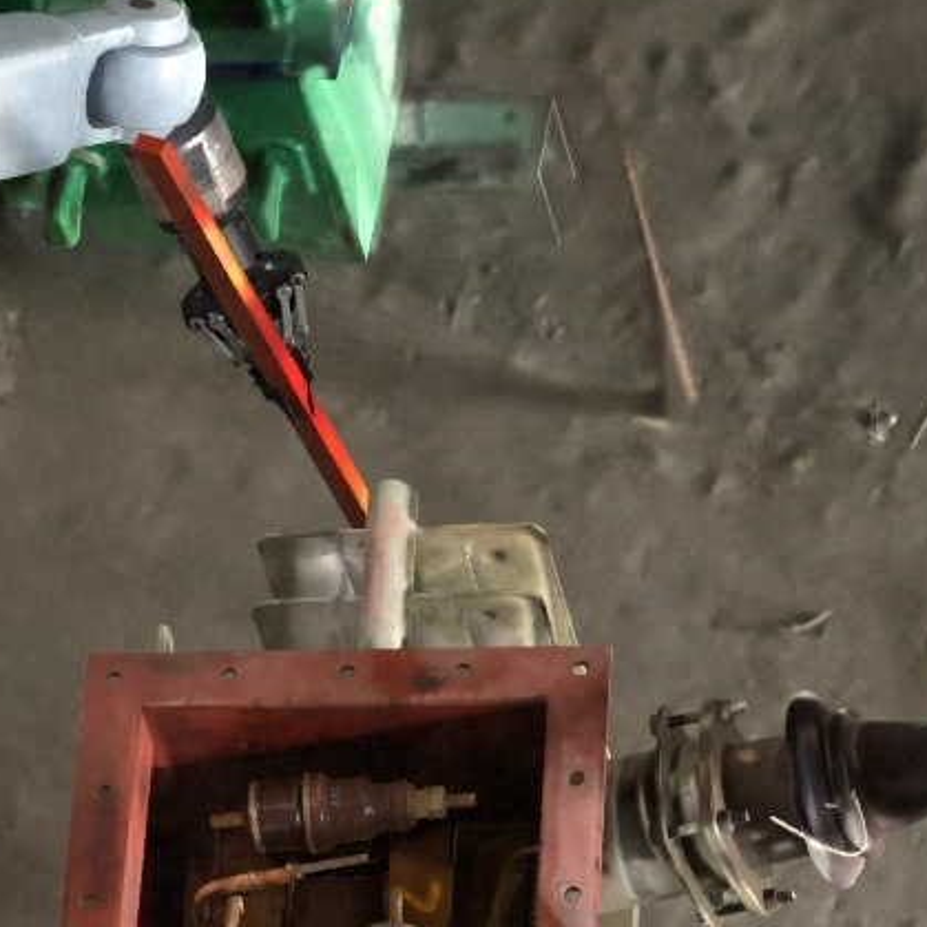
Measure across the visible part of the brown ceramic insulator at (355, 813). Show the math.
Real size ≈ 9.7 cm
Endpoints: (299, 813), (446, 813)
Size in the image = 446 - 299 = 147 px
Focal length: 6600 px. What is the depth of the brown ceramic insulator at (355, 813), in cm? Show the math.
Depth = focal length * real size / size in the image = 6600 * 9.7 / 147 = 435.5 cm
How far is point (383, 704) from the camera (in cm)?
429.5
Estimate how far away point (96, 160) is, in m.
5.018
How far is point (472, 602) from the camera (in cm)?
443.2
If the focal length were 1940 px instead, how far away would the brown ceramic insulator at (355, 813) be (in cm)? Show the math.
Depth = focal length * real size / size in the image = 1940 * 9.7 / 147 = 128.0 cm
